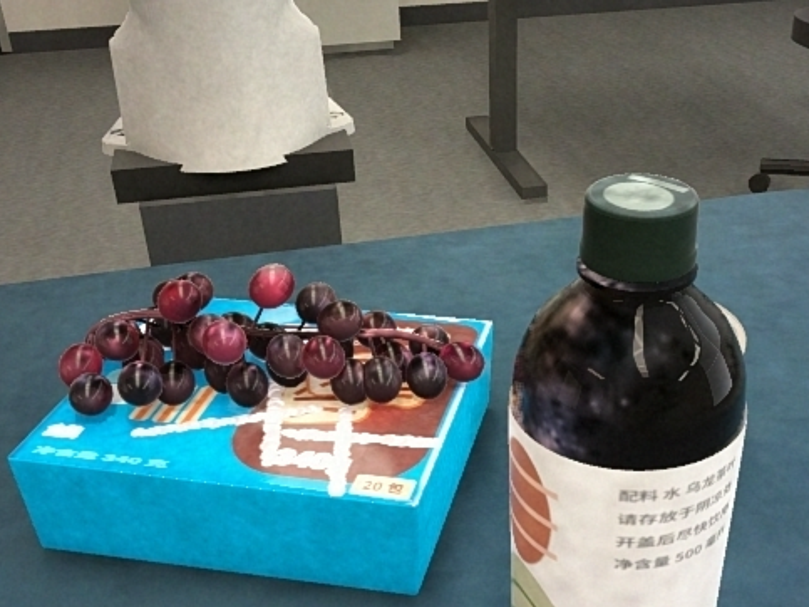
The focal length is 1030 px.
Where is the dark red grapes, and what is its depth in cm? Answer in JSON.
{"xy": [116, 341], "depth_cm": 40.7}
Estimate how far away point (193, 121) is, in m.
0.720
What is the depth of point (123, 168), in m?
0.723
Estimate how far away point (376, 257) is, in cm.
65.5
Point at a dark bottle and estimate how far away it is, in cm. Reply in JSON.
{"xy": [620, 477], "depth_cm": 26.7}
